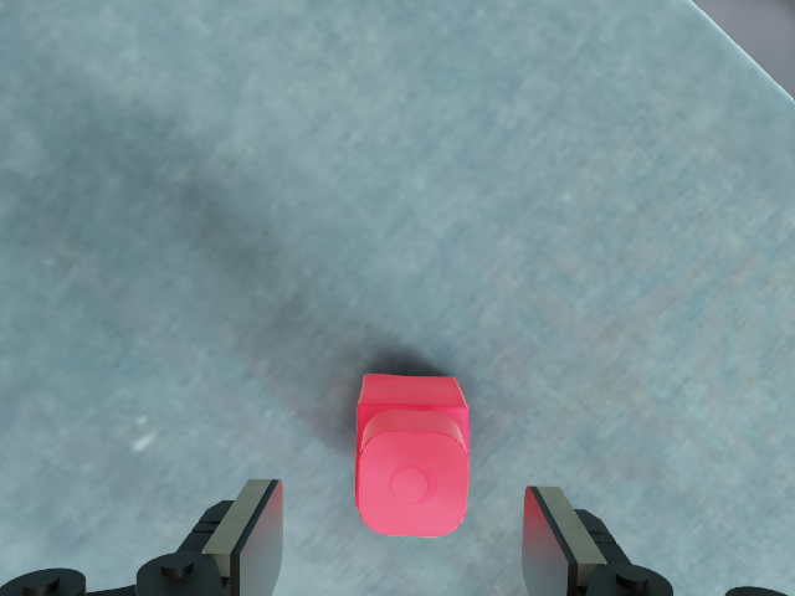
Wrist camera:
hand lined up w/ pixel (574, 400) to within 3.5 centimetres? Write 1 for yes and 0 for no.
0

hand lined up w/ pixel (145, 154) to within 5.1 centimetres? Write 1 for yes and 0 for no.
0

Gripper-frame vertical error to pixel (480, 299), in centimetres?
up: 4 centimetres

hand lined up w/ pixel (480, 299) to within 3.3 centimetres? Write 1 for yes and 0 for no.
0

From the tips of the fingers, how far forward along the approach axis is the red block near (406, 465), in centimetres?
3 centimetres

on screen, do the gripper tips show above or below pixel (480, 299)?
below

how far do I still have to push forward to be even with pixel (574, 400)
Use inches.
3 inches

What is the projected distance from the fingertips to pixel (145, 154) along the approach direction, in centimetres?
8 centimetres

